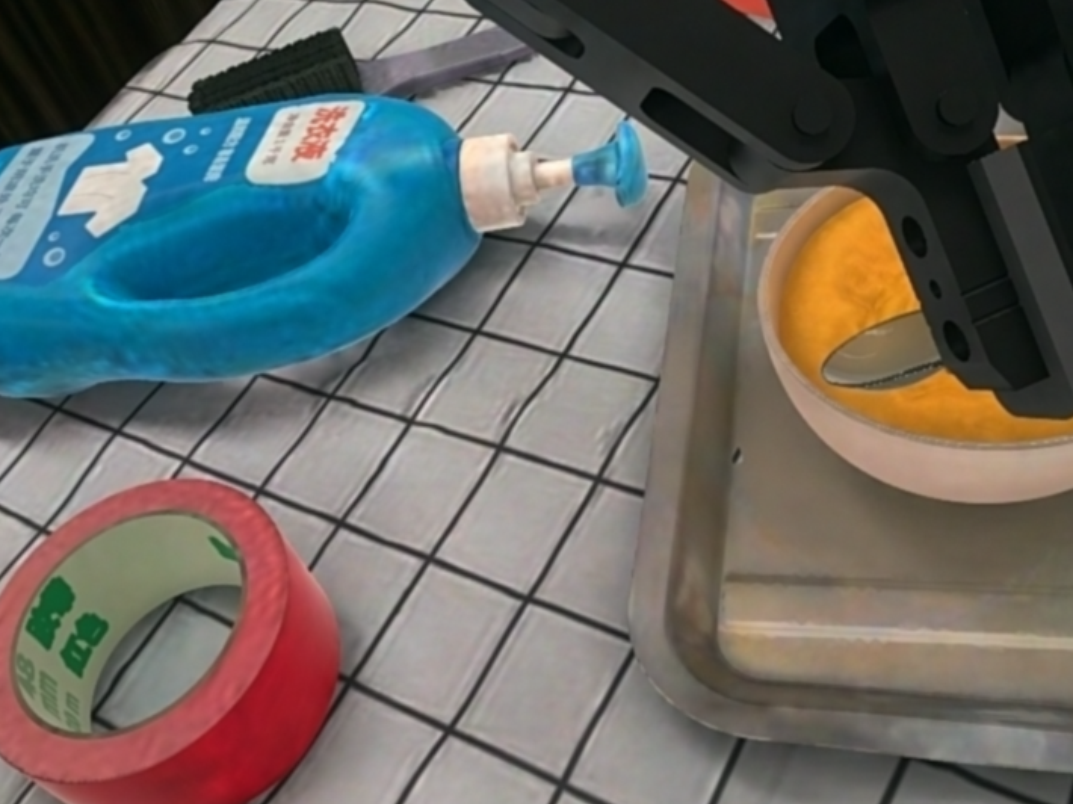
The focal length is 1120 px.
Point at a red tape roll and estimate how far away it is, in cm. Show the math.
Position in the image: (21, 705)
Opposite edges: (12, 766), (300, 560)
Apparent span = sqrt((300 - 12)^2 + (766 - 560)^2) = 354 px
Real span: about 9.5 cm
Depth = focal length * real span / apparent span = 1120 * 9.5 / 354 = 30.1 cm
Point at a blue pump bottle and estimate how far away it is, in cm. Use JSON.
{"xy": [289, 277], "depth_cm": 39.1}
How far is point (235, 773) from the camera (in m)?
0.312
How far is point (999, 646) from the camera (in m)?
0.290
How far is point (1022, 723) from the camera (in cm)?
26.5
